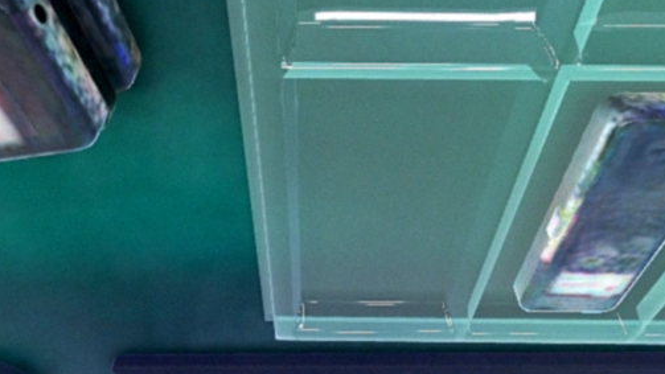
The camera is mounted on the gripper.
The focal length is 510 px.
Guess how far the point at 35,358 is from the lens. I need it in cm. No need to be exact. Roughly 31 cm
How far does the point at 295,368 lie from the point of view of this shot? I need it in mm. Roughly 300 mm
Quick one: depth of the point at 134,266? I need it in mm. Roughly 246 mm
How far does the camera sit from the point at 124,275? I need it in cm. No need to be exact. Roughly 25 cm
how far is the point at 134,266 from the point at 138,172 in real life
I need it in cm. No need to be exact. Roughly 6 cm
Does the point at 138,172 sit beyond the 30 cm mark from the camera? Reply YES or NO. NO
